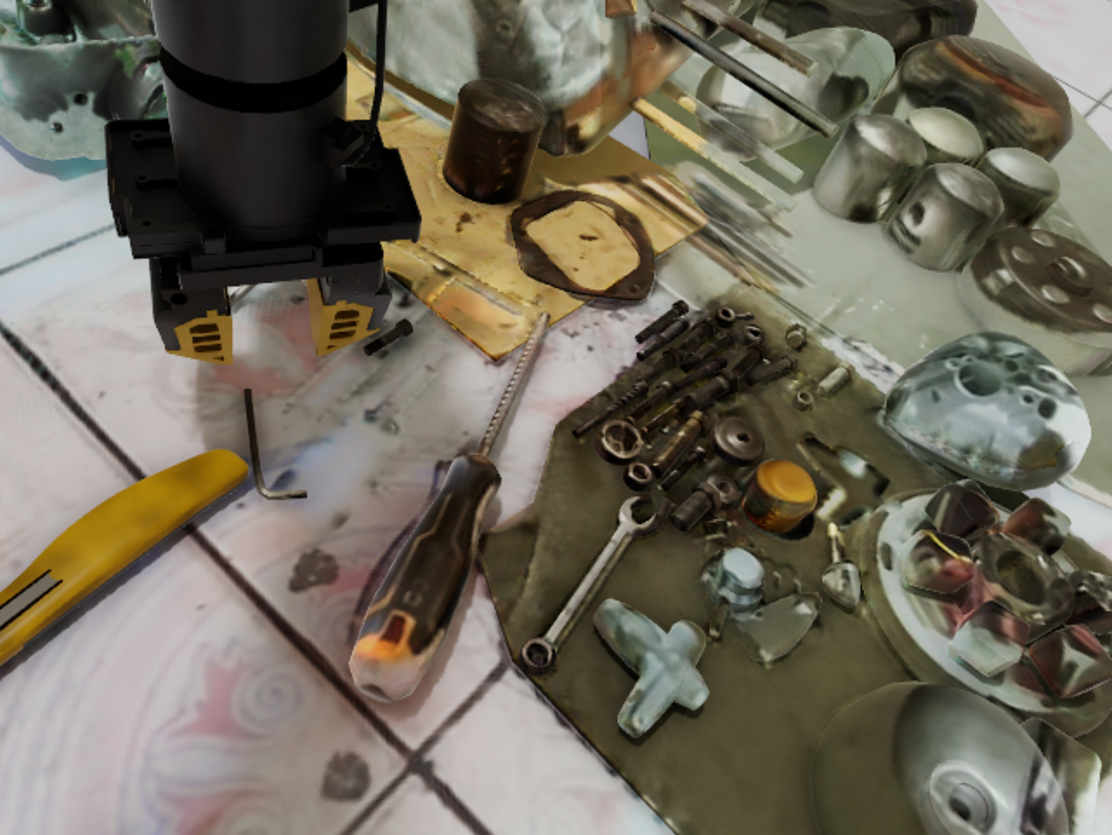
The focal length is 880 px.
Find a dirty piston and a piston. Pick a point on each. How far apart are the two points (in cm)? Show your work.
Dirty piston: at (498, 164), depth ≈ 51.0 cm
Piston: at (958, 210), depth ≈ 56.3 cm
Gap in the image plane ≈ 29.4 cm
Depth gap = 56.3 − 51.0 = 5.3 cm
Distance = √(gap in the image plane² + depth gap²) = √(29.4² + 5.3²) = 29.9 cm
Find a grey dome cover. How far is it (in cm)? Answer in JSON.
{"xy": [932, 792], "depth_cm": 30.9}
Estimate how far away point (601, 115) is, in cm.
53.0
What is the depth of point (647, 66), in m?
0.516
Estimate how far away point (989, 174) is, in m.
0.605
